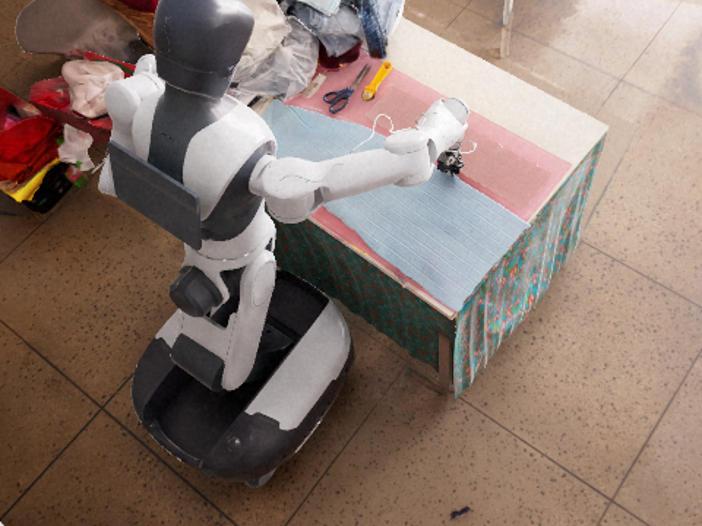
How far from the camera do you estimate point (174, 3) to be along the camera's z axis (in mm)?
1407

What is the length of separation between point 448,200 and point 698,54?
6.068 ft

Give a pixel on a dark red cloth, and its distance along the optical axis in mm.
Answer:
(331, 59), 2364 mm

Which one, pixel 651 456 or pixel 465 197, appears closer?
pixel 465 197

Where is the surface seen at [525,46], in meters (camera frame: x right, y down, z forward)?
(0.815, -1.012, 3.386)

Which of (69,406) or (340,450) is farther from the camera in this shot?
(69,406)

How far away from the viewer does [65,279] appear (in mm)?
3079

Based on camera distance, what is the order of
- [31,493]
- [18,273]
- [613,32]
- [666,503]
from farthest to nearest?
1. [613,32]
2. [18,273]
3. [31,493]
4. [666,503]

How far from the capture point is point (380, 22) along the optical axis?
2344 millimetres

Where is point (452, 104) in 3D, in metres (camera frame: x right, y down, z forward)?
(0.269, -0.419, 1.924)

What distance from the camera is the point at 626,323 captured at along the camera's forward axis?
270.6 centimetres

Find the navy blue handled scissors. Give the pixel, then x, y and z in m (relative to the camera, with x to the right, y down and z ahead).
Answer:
(350, 89), at (-0.002, -0.564, 2.375)

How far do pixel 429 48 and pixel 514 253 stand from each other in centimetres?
79.5

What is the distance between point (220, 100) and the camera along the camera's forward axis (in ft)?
5.309

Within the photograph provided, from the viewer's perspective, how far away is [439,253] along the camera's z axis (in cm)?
206.6

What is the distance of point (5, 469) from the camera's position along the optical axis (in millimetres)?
2723

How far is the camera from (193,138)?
62.01 inches

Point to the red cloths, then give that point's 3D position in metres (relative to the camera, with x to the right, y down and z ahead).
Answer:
(0,149), at (-1.394, -0.451, 2.932)

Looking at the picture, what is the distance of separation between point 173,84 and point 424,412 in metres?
1.590

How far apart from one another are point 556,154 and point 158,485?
1.781 meters
